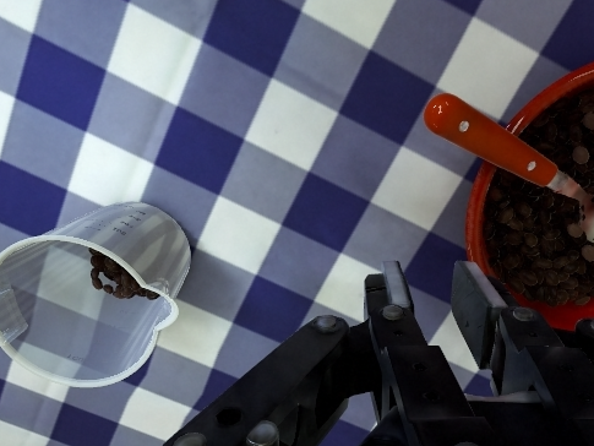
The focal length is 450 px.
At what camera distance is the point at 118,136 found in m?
0.28

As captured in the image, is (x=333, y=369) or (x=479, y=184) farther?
(x=479, y=184)

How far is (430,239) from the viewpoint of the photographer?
289 millimetres

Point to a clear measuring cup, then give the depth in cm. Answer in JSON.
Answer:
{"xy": [23, 292], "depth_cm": 25.3}

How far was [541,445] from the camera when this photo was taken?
0.08 metres

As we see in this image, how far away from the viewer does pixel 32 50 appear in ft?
0.89

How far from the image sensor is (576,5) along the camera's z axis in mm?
236

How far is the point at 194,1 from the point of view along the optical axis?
254mm

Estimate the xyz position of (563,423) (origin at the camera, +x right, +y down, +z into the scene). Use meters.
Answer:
(0.048, 0.036, 0.078)

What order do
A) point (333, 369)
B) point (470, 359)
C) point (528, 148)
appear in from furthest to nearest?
point (470, 359)
point (528, 148)
point (333, 369)

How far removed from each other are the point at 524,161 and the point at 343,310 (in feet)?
0.52

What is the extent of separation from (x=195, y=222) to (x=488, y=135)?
0.611ft

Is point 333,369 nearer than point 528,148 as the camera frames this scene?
Yes

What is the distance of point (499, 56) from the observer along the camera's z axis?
0.25 m

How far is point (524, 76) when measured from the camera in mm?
251

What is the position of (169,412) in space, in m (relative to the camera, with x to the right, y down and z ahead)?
(-0.095, 0.143, 0.353)

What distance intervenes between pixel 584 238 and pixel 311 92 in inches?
7.08

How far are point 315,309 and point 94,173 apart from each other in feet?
0.55
